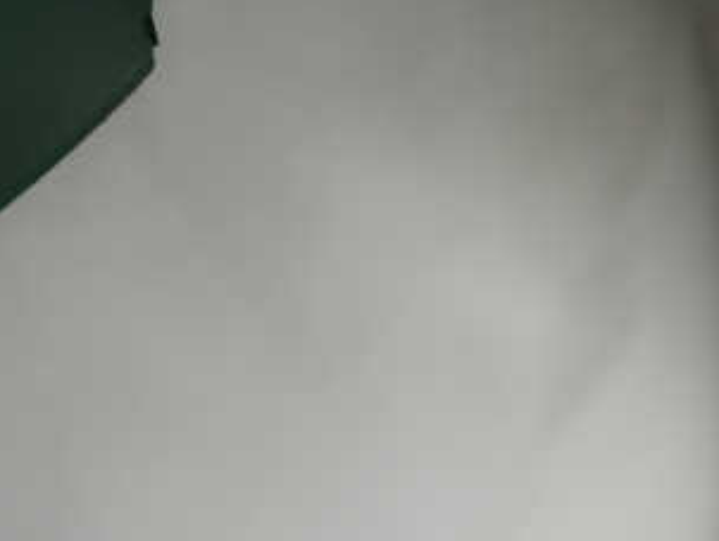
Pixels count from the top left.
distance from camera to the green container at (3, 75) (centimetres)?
Around 55.9 cm.
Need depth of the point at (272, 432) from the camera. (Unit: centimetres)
Around 96.8 cm.
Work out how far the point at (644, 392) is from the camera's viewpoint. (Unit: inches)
Around 60.5 in.
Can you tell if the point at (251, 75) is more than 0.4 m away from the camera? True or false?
True.
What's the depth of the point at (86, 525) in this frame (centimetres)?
Around 83.7 cm.
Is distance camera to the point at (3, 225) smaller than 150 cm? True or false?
True.
